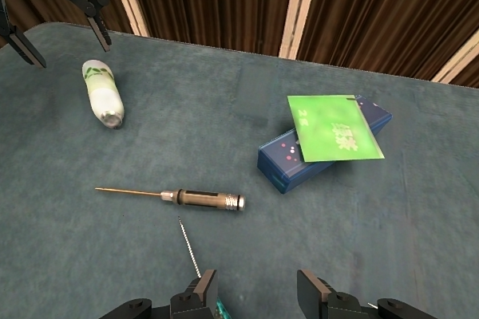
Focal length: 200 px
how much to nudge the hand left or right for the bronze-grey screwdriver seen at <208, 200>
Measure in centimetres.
My estimate is 4.7 centimetres left.
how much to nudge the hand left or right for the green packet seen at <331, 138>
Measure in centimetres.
My estimate is 8.6 centimetres right.
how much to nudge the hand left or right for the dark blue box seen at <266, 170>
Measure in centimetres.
My estimate is 1.7 centimetres right.
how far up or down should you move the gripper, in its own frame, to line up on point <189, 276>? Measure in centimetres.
You'd move 1.9 centimetres down.
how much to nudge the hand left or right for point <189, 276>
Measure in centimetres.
My estimate is 6.2 centimetres left.
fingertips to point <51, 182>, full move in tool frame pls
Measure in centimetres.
It's 24.2 centimetres left, 7.9 centimetres up and 11.2 centimetres forward.
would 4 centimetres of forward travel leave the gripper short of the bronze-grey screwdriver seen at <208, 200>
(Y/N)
Y
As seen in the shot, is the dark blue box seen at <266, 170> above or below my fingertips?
In the shot, the dark blue box seen at <266, 170> is above the fingertips.
